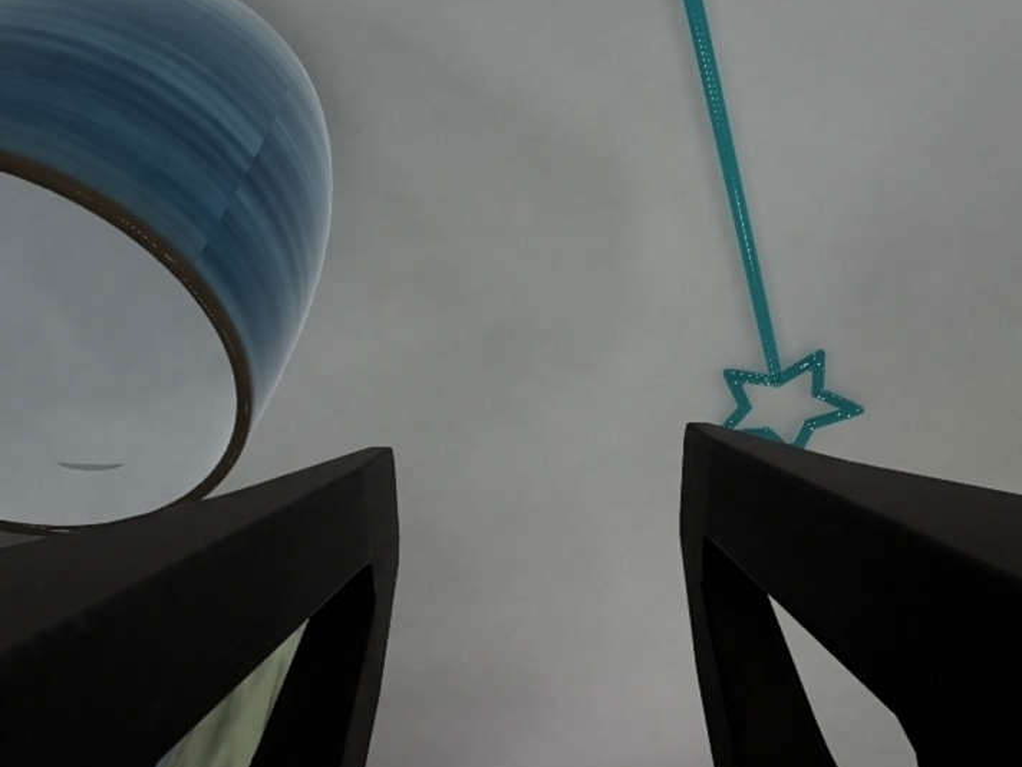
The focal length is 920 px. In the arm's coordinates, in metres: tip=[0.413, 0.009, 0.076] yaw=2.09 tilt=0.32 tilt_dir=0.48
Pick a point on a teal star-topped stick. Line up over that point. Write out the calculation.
Teal star-topped stick: at (702, 32)
Where the gripper would land: (550, 56)
Error right in the picture ≈ 0.032 m
Error up in the picture ≈ 0.007 m
Picture right, in the arm's axes = (cos(yaw), sin(yaw)) = (cos(2.09), sin(2.09)) = (-0.496, 0.868)
Picture up, in the arm's axes = (-sin(yaw), cos(yaw)) = (-0.868, -0.496)
Move = error right × picture right + error up × picture up = 0.032 × (-0.496, 0.868) + 0.007 × (-0.868, -0.496) = (-0.022, 0.024) m
Target = tip + move = (0.413, 0.009) + (-0.022, 0.024) = (0.391, 0.033) m
Distance to move = √((-0.022)² + 0.024²) = 0.033 m
Lined up already (within 0.02 m)? 0.033 ≥ 0.02, so no
